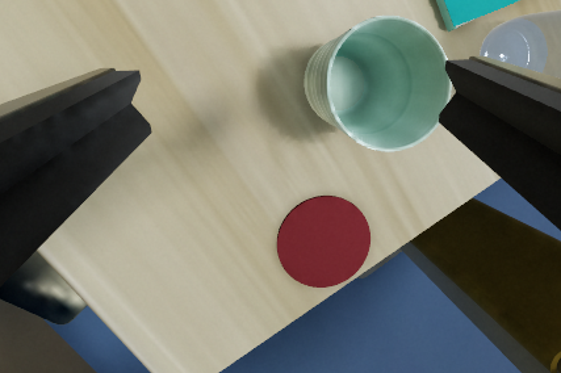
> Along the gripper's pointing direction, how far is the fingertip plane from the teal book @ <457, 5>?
20.5 cm
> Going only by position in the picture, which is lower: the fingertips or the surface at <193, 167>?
the surface at <193, 167>
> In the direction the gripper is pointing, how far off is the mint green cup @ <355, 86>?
18.7 cm
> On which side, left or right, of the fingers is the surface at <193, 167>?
left
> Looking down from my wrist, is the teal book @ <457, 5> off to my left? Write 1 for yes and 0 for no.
0
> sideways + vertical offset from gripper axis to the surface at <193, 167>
left: 8.7 cm and down: 11.1 cm
